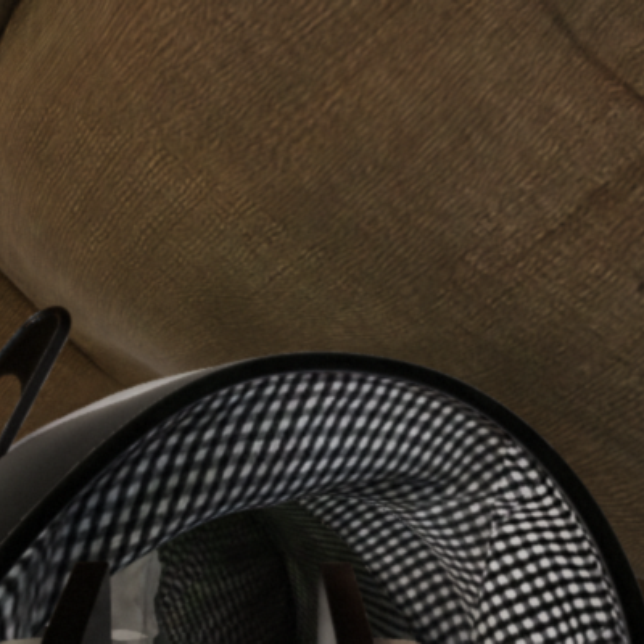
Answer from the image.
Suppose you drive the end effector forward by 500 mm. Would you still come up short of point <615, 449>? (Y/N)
N

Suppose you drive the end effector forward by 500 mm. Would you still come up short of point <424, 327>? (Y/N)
N

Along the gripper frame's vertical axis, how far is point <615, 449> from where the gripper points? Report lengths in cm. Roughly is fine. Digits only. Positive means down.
7

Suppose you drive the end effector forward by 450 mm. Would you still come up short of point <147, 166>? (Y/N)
N

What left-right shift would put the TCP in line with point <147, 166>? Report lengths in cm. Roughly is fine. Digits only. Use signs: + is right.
-5

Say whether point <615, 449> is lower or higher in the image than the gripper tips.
higher

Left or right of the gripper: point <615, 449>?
right

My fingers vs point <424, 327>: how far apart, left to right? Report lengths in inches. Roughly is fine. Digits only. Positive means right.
5

